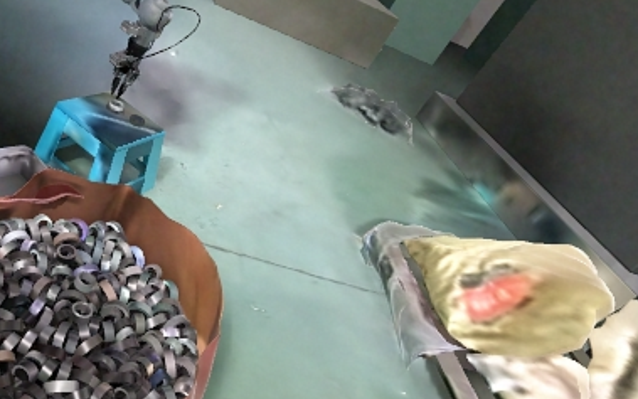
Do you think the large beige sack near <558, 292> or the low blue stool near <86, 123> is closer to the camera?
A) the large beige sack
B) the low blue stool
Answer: B
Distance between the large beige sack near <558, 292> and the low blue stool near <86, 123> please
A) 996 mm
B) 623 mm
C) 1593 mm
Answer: C
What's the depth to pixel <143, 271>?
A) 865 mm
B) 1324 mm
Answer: A
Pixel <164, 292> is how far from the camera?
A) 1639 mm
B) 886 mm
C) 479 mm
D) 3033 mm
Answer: B
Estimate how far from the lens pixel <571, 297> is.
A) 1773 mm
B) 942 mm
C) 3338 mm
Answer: A
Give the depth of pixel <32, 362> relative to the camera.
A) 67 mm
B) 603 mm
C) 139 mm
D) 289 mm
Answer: B
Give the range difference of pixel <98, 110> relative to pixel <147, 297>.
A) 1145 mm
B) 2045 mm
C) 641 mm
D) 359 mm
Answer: C
